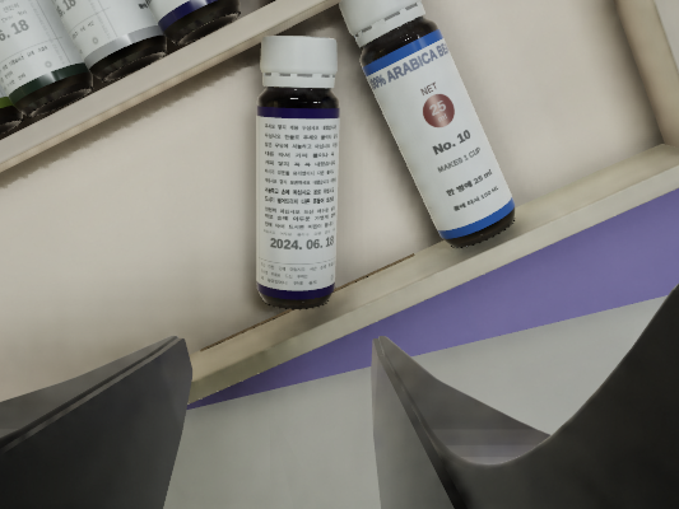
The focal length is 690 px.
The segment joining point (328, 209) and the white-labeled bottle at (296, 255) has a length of 1.6 centimeters.
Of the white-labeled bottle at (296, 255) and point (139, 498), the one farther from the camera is the white-labeled bottle at (296, 255).
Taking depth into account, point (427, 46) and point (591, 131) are 6.3 centimeters apart.
